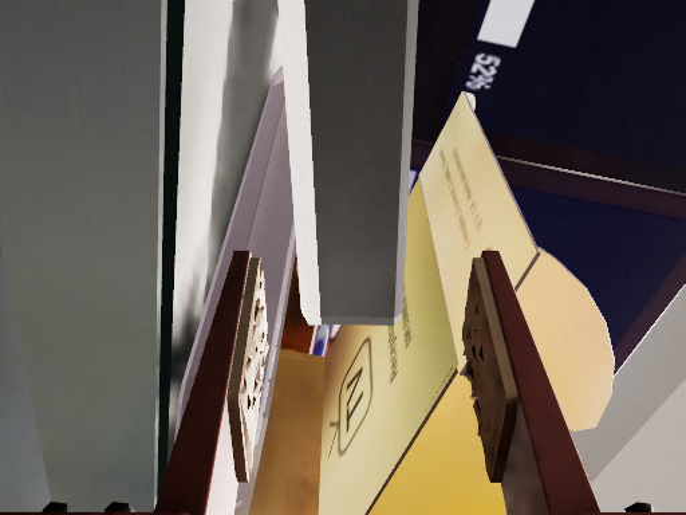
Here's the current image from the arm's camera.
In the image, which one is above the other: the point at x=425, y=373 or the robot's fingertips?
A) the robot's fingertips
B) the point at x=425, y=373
A) the robot's fingertips
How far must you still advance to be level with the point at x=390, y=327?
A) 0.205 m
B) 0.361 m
A) 0.205 m
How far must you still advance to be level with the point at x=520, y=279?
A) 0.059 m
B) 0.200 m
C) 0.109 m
C) 0.109 m
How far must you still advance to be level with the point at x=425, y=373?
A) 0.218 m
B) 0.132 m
B) 0.132 m
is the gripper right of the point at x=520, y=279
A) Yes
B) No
B) No
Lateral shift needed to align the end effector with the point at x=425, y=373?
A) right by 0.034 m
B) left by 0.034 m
A) right by 0.034 m
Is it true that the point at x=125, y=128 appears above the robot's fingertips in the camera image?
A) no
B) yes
B) yes
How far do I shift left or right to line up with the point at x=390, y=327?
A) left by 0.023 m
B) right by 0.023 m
B) right by 0.023 m
